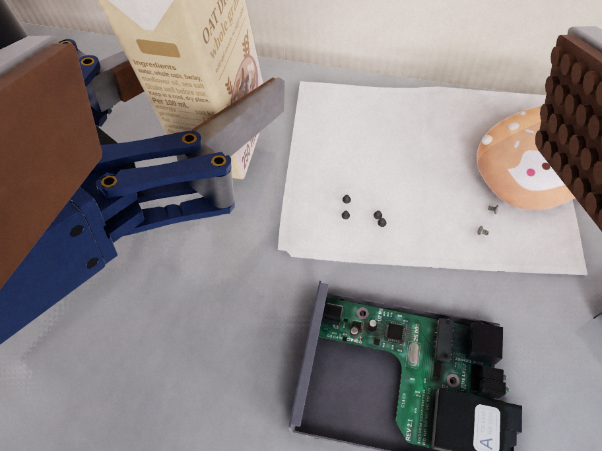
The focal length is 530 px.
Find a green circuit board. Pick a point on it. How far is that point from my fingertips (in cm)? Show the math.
Where the fingertips would meet: at (317, 73), depth ≈ 9.9 cm
Green circuit board: at (413, 339), depth ≈ 27.2 cm
Forward = object depth − fingertip depth = 27.2 − 9.9 = 17.3 cm
Right of the fingertips ≈ 4.3 cm
Down from the fingertips ≈ 10.5 cm
Straight-line distance = √(forward² + right² + down²) = √(17.3² + 4.3² + 10.5²) = 20.7 cm
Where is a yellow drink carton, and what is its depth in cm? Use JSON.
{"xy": [164, 36], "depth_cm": 21.2}
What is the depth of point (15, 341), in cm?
27.6
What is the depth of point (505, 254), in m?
0.302
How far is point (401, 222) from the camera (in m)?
0.312
